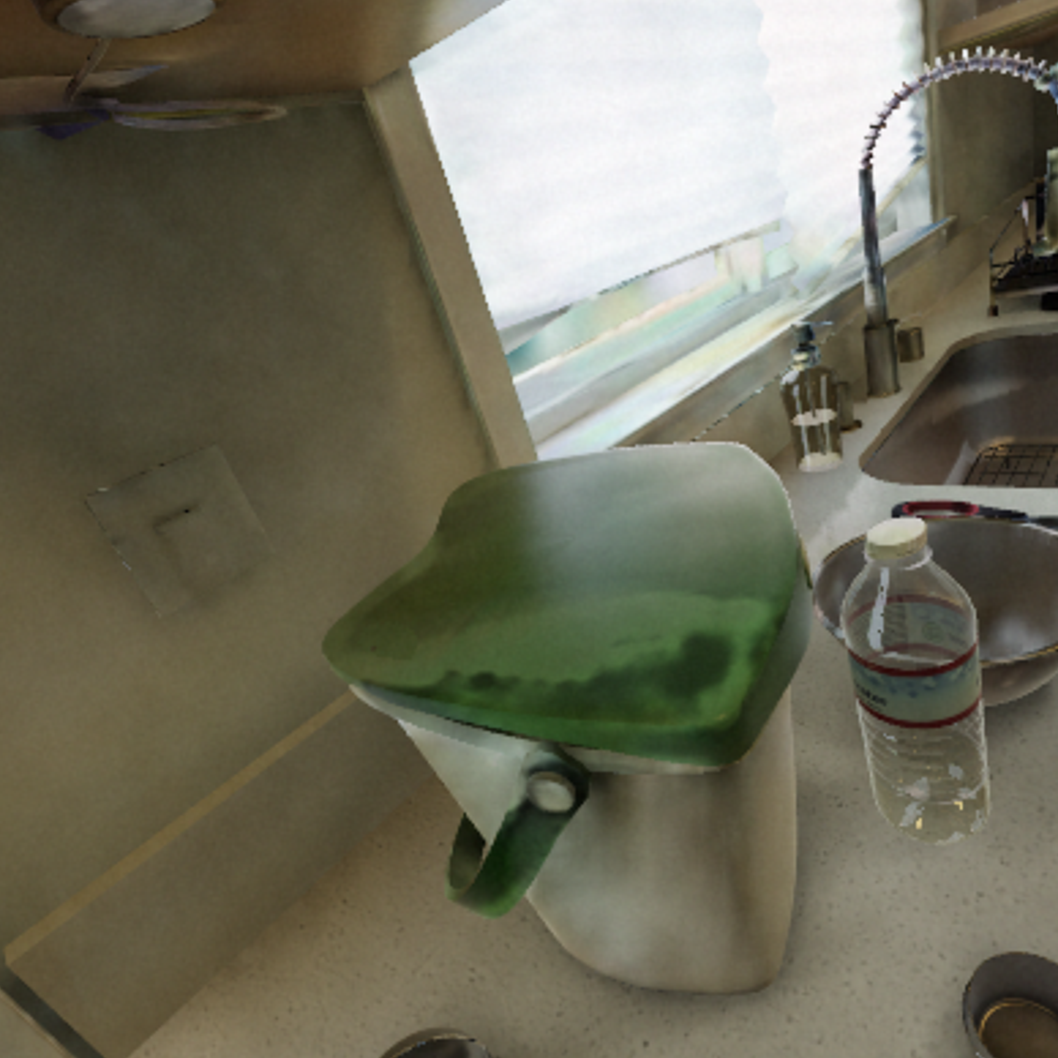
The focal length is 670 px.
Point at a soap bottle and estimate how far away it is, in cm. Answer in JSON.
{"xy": [822, 440], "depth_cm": 87.8}
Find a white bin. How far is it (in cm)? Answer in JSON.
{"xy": [584, 631], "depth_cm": 27.1}
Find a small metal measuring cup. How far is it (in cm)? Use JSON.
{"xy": [1029, 1018], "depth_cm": 30.2}
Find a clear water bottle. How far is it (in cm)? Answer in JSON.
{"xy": [914, 775], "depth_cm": 36.5}
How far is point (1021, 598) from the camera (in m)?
0.531
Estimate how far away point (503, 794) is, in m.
0.286
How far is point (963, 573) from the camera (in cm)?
56.4
